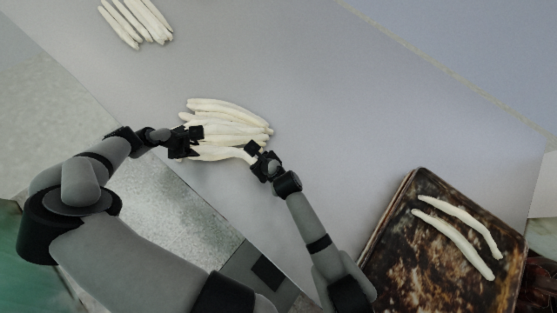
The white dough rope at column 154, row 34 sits 92.3 cm from the camera.
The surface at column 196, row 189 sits 72.0 cm from the camera.
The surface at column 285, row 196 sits 51.0 cm from the camera.
